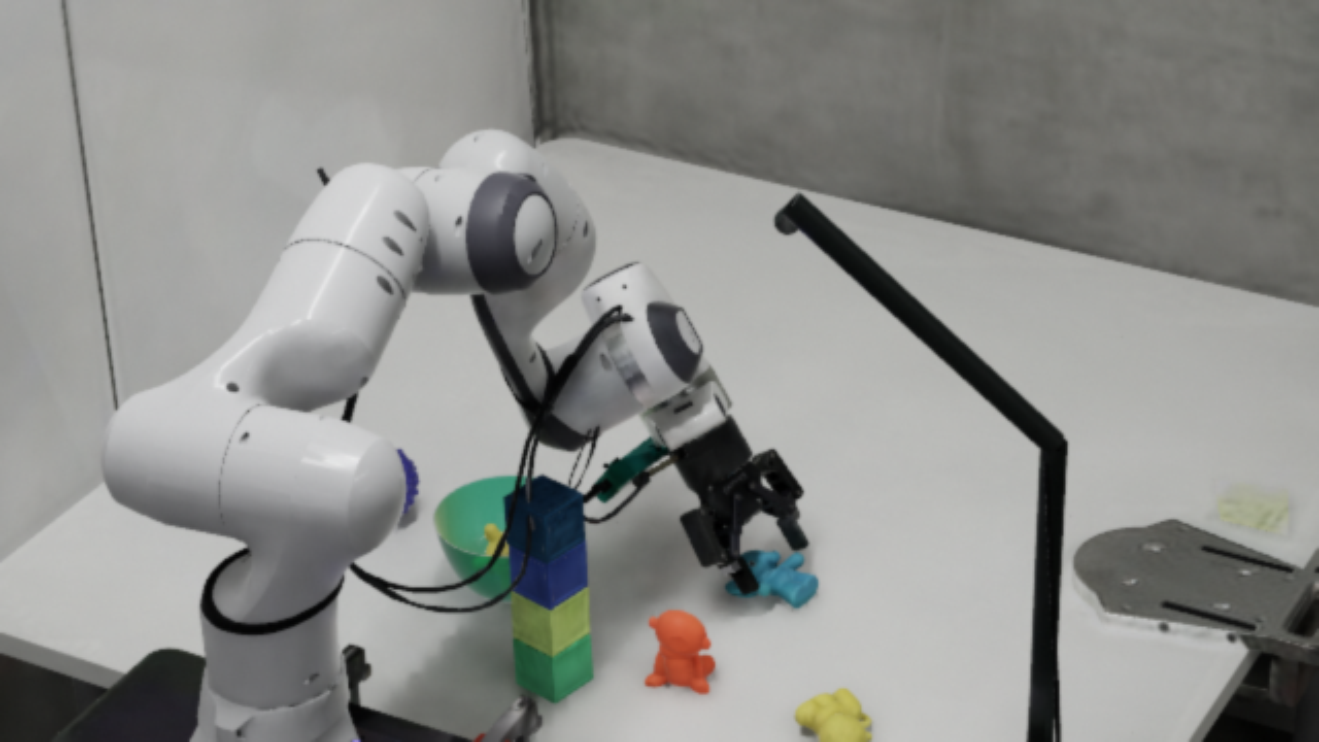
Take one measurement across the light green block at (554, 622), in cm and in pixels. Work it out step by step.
True size ~ 7.3 cm
Edge pixels: (513, 625), (589, 621)
Apparent size = sqrt((589 - 513)**2 + (625 - 621)**2) = 76 px
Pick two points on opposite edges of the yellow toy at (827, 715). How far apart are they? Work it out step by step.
True size ~ 6.7 cm
Edge pixels: (795, 715), (865, 715)
Apparent size = 865 - 795 = 70 px
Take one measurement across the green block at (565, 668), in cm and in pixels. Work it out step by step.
True size ~ 7.6 cm
Edge pixels: (515, 672), (593, 666)
Apparent size = sqrt((593 - 515)**2 + (672 - 666)**2) = 78 px
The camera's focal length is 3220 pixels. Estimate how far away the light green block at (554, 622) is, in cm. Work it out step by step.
Distance = focal length * true size / apparent size = 3220 * 7.3 / 76 = 309.3 cm
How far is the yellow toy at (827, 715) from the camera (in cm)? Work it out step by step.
Distance = focal length * true size / apparent size = 3220 * 6.7 / 70 = 308.2 cm
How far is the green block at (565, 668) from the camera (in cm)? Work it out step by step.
Distance = focal length * true size / apparent size = 3220 * 7.6 / 78 = 313.7 cm
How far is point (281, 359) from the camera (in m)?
2.59
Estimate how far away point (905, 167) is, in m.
3.95
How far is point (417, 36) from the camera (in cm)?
384.9
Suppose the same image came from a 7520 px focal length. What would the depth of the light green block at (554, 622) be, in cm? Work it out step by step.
Distance = focal length * true size / apparent size = 7520 * 7.3 / 76 = 722.3 cm
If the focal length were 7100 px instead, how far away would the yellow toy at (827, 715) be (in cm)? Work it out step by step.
Distance = focal length * true size / apparent size = 7100 * 6.7 / 70 = 679.6 cm
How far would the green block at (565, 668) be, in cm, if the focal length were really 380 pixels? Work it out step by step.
Distance = focal length * true size / apparent size = 380 * 7.6 / 78 = 37.0 cm
